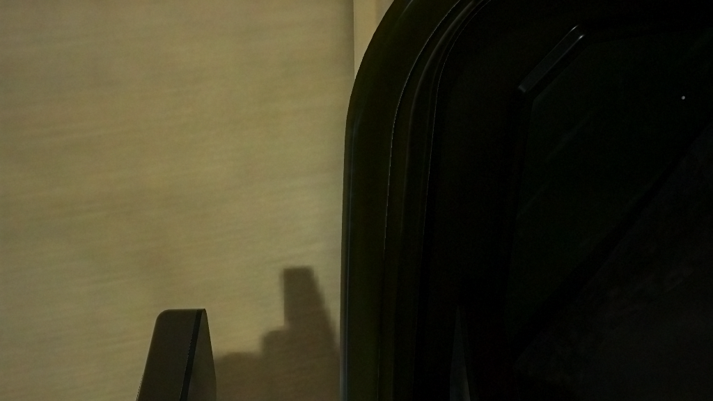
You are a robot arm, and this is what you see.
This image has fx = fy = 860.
Input: How far back from the lens is the point at (150, 245) in centimetres? Answer in JSON.
Output: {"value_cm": 21.4}
Input: Distance of the point at (103, 102) from the lens in centimetres? Answer in JSON.
Output: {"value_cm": 18.8}
Input: Distance from camera: which is greater, the point at (360, 99) or the point at (613, 81)? Answer in JSON.
Output: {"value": "point at (613, 81)"}
